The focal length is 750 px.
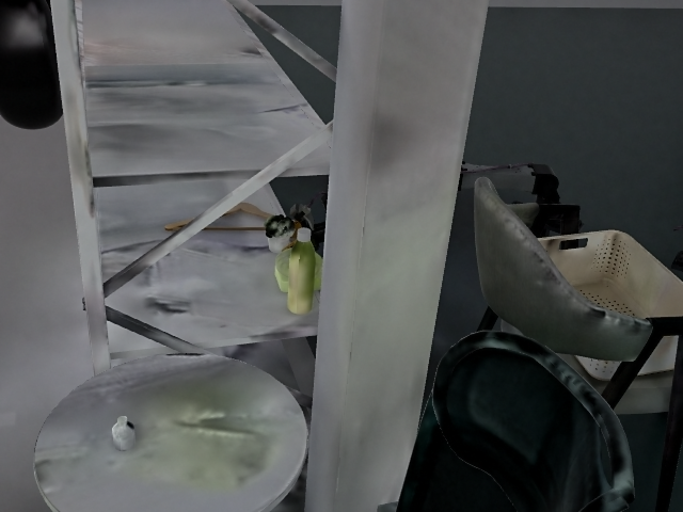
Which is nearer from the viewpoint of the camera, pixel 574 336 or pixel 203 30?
pixel 574 336

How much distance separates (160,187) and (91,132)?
771 mm

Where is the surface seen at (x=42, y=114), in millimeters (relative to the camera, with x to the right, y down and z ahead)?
(-544, -257, 1371)

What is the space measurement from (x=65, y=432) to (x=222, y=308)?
53.2cm

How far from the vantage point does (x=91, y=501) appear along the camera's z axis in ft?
4.30

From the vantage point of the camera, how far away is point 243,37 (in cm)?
251.5

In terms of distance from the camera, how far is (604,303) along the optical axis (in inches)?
69.73

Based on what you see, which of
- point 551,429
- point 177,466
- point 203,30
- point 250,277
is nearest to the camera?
point 551,429

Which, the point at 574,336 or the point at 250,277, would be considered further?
the point at 250,277

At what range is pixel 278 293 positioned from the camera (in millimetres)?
1959

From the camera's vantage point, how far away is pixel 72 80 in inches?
52.50

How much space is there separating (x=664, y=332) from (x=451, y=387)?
1.937ft

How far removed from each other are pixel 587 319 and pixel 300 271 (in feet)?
2.30

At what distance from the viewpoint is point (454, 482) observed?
1.12m

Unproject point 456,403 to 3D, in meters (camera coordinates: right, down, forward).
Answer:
(0.156, 0.201, 1.027)

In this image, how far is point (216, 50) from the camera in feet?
7.72

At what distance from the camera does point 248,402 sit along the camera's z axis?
1.56 meters
